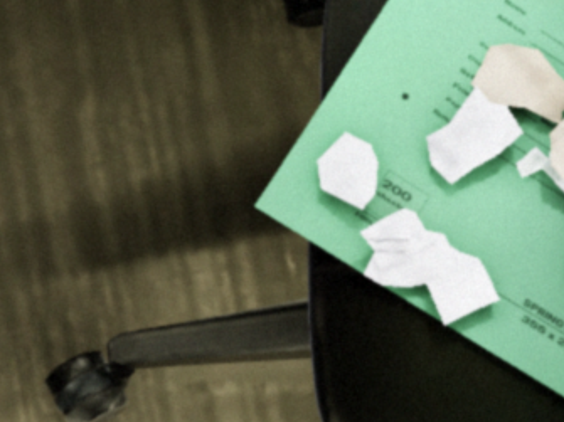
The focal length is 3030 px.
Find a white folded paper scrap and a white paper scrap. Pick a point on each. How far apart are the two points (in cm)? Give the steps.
White folded paper scrap: at (477, 283), depth: about 205.9 cm
White paper scrap: at (340, 177), depth: about 206.2 cm
Offset across the image: about 11.7 cm
Depth offset = 206.2 - 205.9 = 0.3 cm
Distance = sqrt(offset across the image^2 + depth offset^2) = sqrt(11.7^2 + 0.3^2) = 11.7 cm
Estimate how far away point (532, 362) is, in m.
2.063
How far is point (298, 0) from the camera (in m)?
2.615
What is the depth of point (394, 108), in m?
2.105
